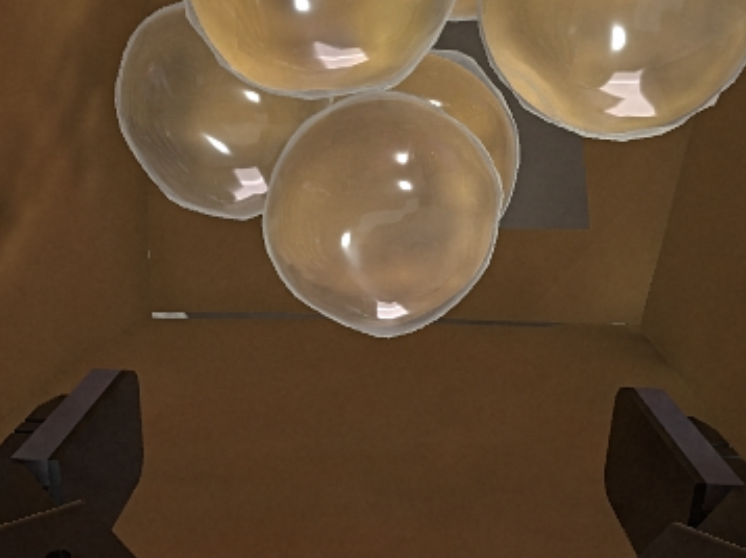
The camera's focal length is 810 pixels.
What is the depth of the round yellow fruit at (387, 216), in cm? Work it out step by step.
True size ≈ 7.5 cm
Opposite edges: (287, 141), (475, 283)
Size in pixels = √((475 − 287)² + (283 − 141)²) = 236 px
Depth = focal length × true size ÷ size in pixels = 810 × 7.5 ÷ 236 = 25.7 cm
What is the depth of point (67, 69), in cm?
29.5
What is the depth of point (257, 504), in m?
0.24
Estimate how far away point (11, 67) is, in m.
0.26
